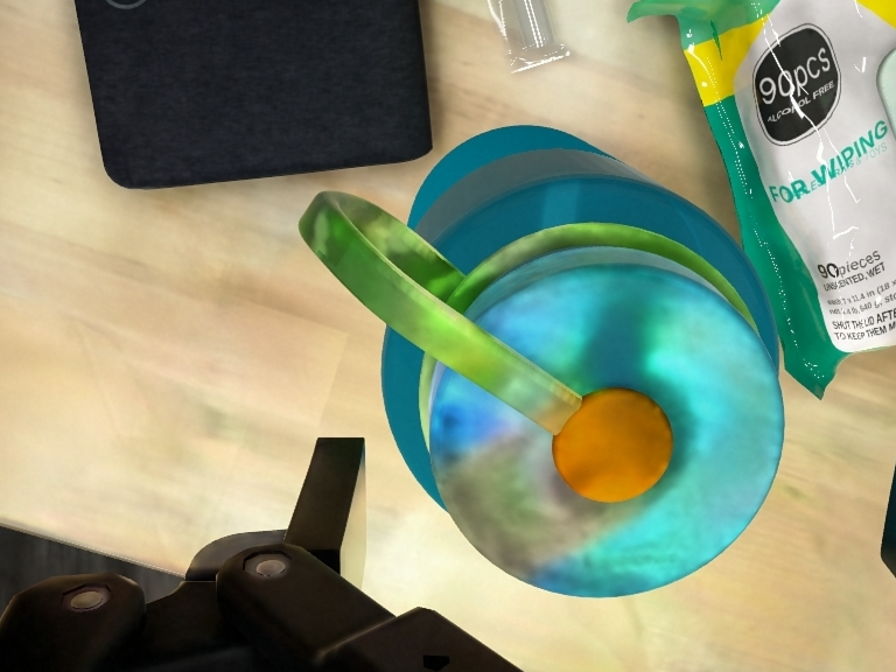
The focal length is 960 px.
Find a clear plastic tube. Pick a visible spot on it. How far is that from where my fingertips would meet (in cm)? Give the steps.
Where the fingertips would meet: pixel (616, 467), depth ≈ 17.1 cm
Clear plastic tube: pixel (536, 26), depth ≈ 34.9 cm
Ahead = object depth - fingertip depth = 34.9 - 17.1 = 17.8 cm
Right of the fingertips ≈ -0.5 cm
Down from the fingertips ≈ -13.6 cm
Distance = √(ahead² + right² + down²) = √(17.8² + (-0.5)² + (-13.6)²) = 22.4 cm
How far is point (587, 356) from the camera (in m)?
0.18
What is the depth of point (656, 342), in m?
0.18
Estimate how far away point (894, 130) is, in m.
0.33
